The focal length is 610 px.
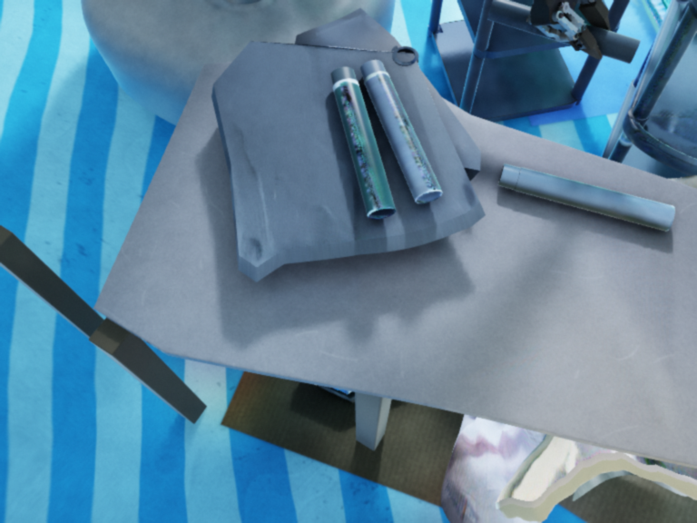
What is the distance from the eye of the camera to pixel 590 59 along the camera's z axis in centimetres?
120.6

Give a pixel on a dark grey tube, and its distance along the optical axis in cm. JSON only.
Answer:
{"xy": [607, 41], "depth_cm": 69.1}

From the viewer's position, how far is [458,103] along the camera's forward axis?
1.30 meters

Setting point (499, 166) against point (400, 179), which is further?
point (499, 166)

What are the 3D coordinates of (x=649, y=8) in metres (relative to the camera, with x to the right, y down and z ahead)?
(0.709, -0.595, 1.438)

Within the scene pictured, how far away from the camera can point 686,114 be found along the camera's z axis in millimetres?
1002

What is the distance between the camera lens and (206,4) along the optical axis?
1082 mm

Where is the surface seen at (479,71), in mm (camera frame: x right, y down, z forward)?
(248, -359, 1155)

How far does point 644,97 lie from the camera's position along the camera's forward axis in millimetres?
943

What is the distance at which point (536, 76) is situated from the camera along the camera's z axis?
1332 millimetres

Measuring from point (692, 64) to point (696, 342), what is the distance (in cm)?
61.4

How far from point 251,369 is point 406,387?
16.7 centimetres

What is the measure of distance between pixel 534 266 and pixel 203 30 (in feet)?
2.33

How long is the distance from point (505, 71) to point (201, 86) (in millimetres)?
764

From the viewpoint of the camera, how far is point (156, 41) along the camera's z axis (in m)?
1.06

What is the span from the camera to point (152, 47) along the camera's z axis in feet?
3.49

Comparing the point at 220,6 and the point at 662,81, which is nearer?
the point at 662,81

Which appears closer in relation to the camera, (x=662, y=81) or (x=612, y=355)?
(x=612, y=355)
